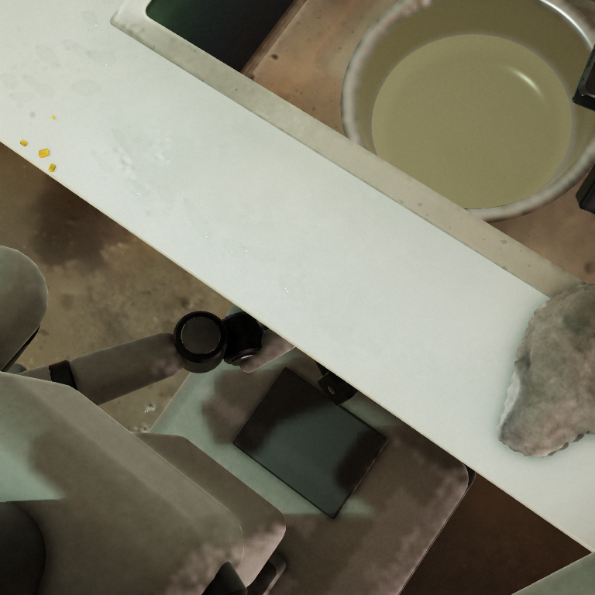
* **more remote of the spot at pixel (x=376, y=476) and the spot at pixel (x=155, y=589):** The spot at pixel (x=376, y=476).
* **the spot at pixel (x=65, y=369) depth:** 79.9 cm.
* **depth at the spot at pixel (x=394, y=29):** 72.0 cm.
